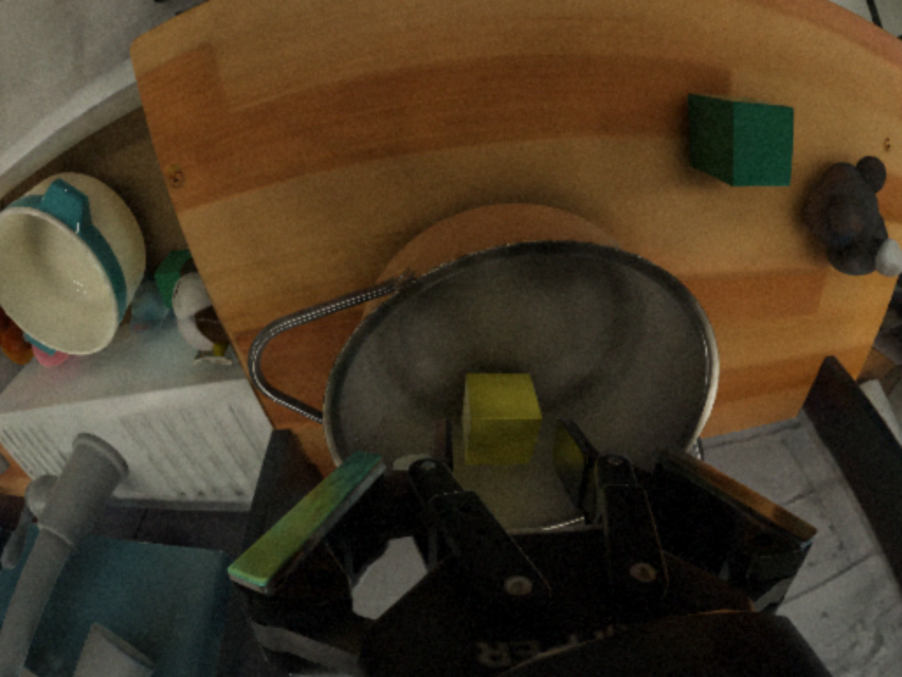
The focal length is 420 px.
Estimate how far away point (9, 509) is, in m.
0.277
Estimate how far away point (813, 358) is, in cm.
18.9
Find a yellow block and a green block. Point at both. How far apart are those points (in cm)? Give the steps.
Yellow block: at (502, 416), depth ≈ 16.4 cm
Green block: at (743, 141), depth ≈ 9.5 cm
Difference in the image plane ≈ 11.6 cm
Depth difference = 16.4 − 9.5 = 6.9 cm
Straight-line distance = √(difference in the image plane² + depth difference²) = √(11.6² + 6.9²) = 13.5 cm
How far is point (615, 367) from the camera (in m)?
0.182
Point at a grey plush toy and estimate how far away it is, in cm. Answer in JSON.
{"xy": [848, 246], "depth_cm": 11.5}
